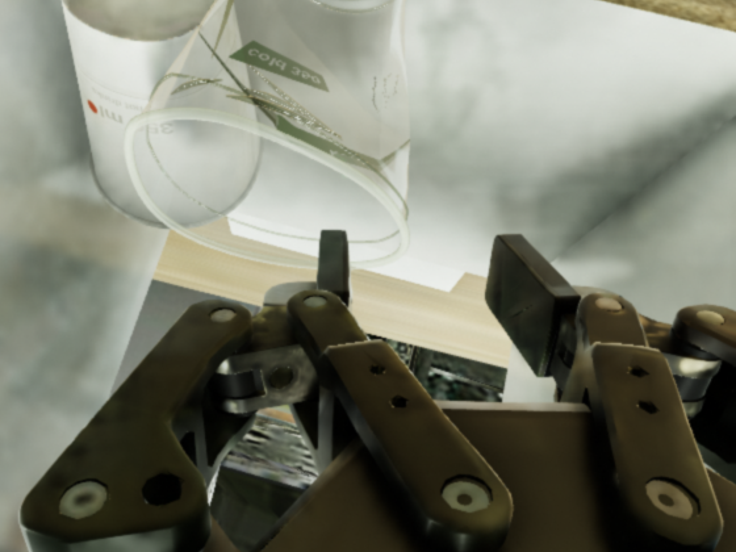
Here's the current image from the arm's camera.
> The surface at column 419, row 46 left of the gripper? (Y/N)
N.
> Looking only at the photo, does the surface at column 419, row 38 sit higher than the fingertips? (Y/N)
Y.
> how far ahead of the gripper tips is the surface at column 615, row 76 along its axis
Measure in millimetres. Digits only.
107
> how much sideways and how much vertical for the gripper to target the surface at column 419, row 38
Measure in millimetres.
right 19 / up 43
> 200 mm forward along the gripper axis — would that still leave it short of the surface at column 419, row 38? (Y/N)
N.
